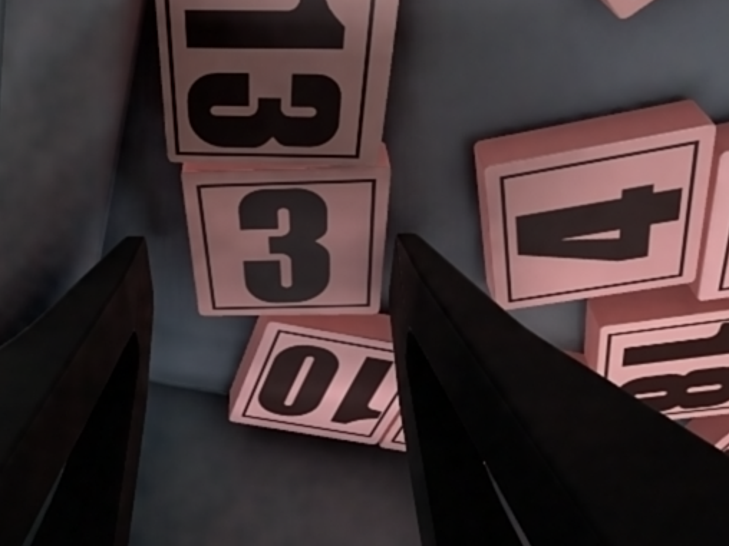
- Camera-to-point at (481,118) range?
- 0.111 metres
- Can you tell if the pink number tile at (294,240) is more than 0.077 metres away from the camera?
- yes
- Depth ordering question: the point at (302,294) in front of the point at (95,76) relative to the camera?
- no
